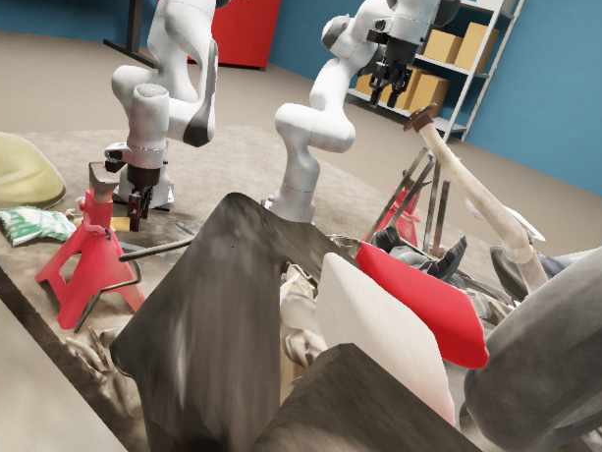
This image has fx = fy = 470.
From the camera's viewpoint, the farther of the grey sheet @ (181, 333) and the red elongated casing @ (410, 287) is the grey sheet.
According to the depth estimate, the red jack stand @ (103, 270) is 96.1 cm from the camera.
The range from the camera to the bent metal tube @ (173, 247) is 79.3 cm.
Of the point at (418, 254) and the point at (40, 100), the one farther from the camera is the point at (40, 100).
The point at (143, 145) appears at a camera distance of 108.1 cm.
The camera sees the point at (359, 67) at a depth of 157.2 cm.
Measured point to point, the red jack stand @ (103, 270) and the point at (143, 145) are 30.2 cm apart.
